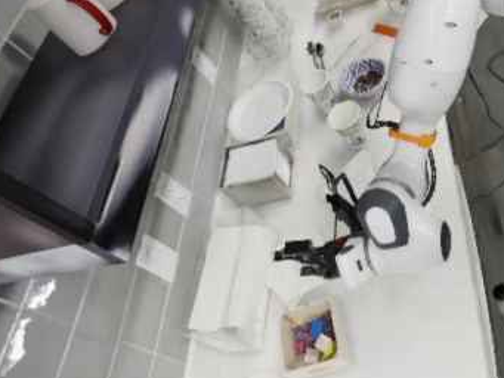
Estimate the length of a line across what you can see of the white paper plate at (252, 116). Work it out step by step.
Real span ≈ 22.4 cm
Edge pixels: (232, 137), (286, 82)
Apparent span = √((286 − 232)² + (137 − 82)²) = 77 px
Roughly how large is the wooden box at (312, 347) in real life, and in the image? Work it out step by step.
Real span ≈ 14.4 cm
Edge pixels: (304, 304), (318, 374)
Apparent span = √((318 − 304)² + (374 − 304)²) = 71 px
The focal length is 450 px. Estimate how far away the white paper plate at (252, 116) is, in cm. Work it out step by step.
Distance from the camera = focal length × real span / apparent span = 450 × 22.4 / 77 = 130.9 cm
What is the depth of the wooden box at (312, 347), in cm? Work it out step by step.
Distance from the camera = focal length × real span / apparent span = 450 × 14.4 / 71 = 91.3 cm
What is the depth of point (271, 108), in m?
1.323
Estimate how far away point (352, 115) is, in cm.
121.2
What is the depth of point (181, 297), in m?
1.028
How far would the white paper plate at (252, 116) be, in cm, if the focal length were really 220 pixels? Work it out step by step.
Distance from the camera = focal length × real span / apparent span = 220 × 22.4 / 77 = 64.0 cm
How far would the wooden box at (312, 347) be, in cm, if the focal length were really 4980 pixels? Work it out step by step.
Distance from the camera = focal length × real span / apparent span = 4980 × 14.4 / 71 = 1010.0 cm
